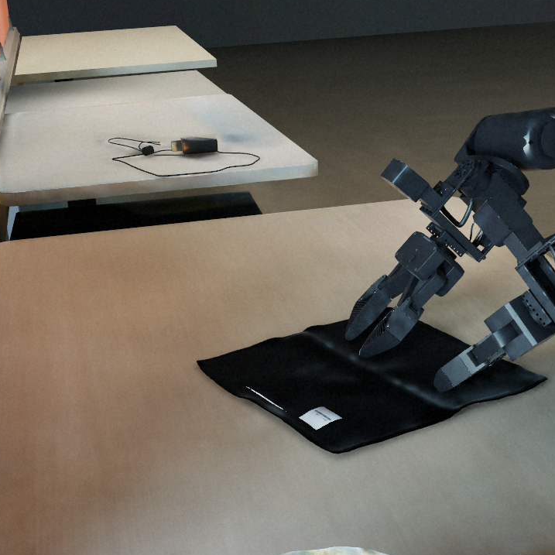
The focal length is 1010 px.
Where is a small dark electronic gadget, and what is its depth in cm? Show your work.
Location: (197, 142)
Edge pixels: (112, 158), (245, 152)
Size in pixels = sqrt((245 - 112)**2 + (158 - 152)**2) = 133 px
True size ~ 31.8 cm
Depth = focal length * true size / size in pixels = 1010 * 31.8 / 133 = 241.5 cm
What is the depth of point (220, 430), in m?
1.15
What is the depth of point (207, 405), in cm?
120.6
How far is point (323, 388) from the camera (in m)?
1.22
